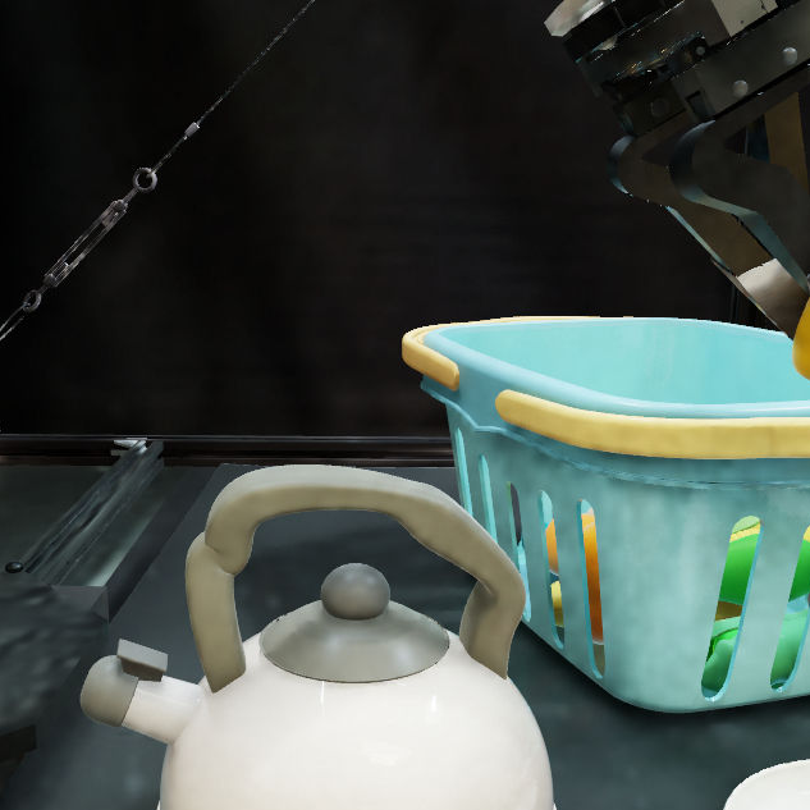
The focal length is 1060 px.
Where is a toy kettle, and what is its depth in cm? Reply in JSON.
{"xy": [444, 768], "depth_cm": 28.1}
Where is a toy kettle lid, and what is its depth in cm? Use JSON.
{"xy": [410, 644], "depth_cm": 30.4}
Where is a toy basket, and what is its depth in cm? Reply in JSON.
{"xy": [655, 449], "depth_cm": 35.1}
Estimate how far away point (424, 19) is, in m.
0.733
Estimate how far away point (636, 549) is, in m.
0.389
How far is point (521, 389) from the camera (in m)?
0.416
